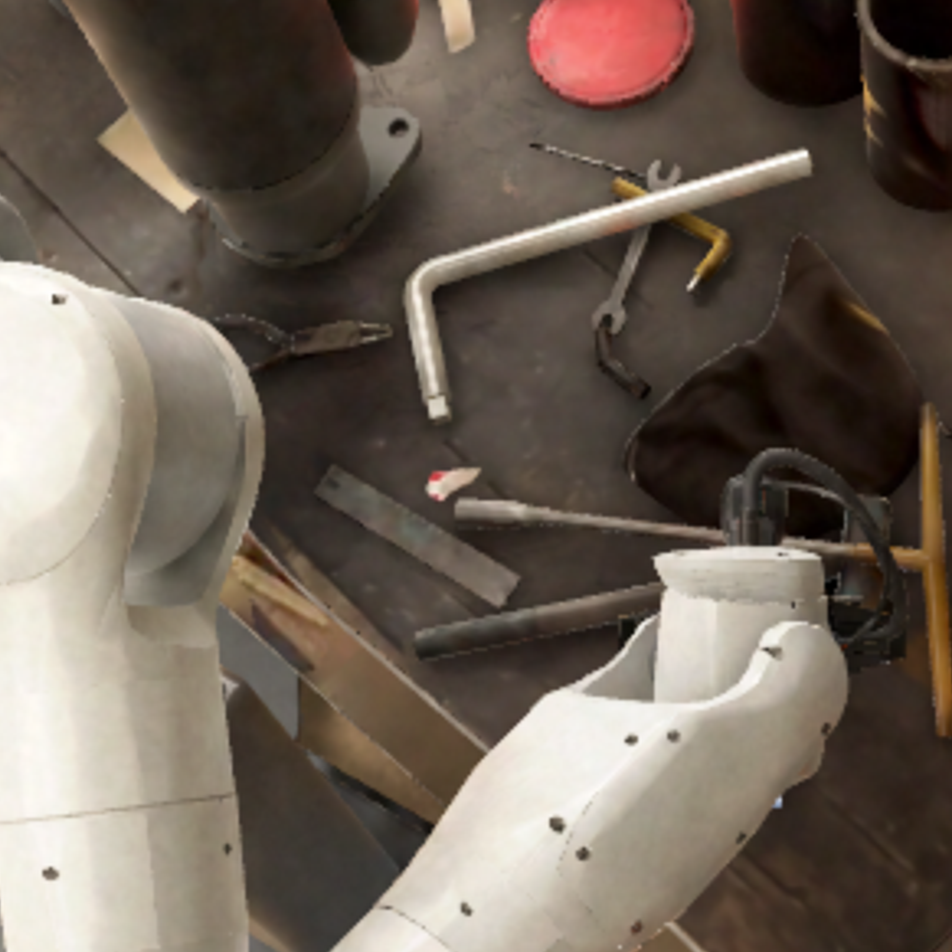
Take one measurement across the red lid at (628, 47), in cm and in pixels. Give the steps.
Actual span ~ 11.0 cm
Opposite edges: (527, 47), (692, 47)
Span in pixels = 692 - 527 = 165 px
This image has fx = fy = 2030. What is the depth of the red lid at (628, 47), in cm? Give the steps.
Distance from the camera = focal length * actual span / span in pixels = 2030 * 11.0 / 165 = 135.3 cm
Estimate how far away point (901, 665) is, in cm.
116.2
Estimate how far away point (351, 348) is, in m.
1.29
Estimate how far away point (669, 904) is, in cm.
82.1
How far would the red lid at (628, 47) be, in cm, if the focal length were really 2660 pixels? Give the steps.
Distance from the camera = focal length * actual span / span in pixels = 2660 * 11.0 / 165 = 177.3 cm
